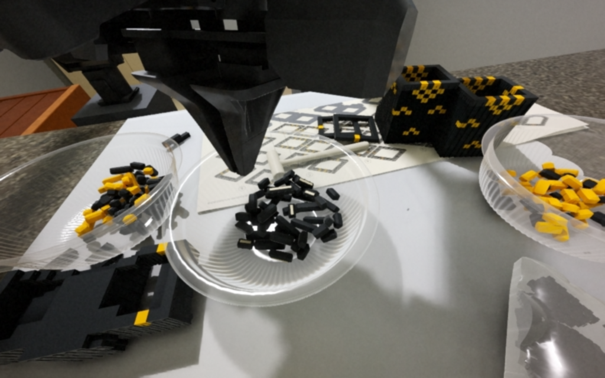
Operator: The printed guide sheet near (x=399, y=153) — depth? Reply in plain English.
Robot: The depth is 272mm.
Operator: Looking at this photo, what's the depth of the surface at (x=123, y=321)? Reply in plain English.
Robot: Close to 128mm.
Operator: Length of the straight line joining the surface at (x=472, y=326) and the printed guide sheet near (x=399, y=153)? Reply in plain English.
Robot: I get 194mm.
